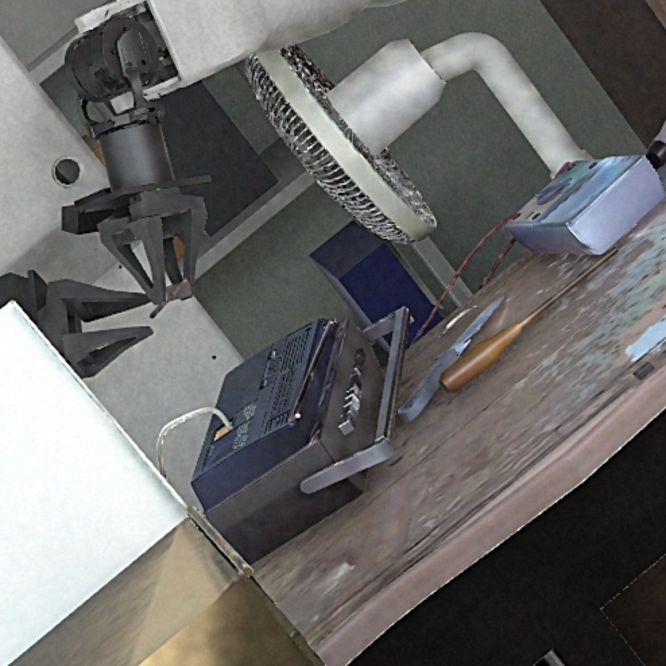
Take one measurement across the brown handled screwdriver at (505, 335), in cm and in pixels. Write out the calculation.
Physical size: about 19.3 cm
Edges: (443, 388), (613, 246)
Size in the image = sqrt((613 - 443)^2 + (388 - 246)^2) = 222 px
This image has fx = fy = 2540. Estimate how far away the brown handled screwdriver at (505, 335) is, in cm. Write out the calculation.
Depth = focal length * physical size / size in the image = 2540 * 19.3 / 222 = 220.8 cm
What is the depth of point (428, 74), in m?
2.69
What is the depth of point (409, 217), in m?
2.66
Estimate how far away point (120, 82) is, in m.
2.23
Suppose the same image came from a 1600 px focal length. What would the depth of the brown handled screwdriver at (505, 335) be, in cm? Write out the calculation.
Depth = focal length * physical size / size in the image = 1600 * 19.3 / 222 = 139.1 cm
